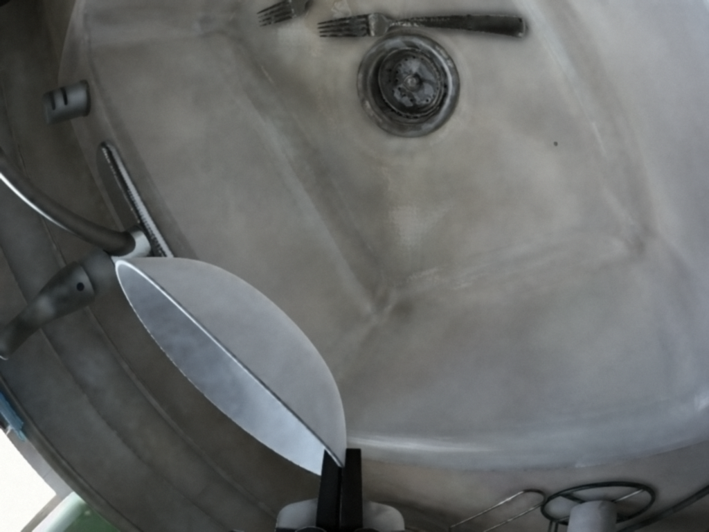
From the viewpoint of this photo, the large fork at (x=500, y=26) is 21.4cm away.
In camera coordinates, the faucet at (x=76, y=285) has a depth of 20.7cm.
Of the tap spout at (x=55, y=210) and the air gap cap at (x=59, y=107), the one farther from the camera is the air gap cap.
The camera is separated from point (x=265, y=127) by 37.0cm.
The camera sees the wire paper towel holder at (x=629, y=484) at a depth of 16.1cm.
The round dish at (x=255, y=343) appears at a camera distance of 8.4cm.
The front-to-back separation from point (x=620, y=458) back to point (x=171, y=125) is 14.8cm.
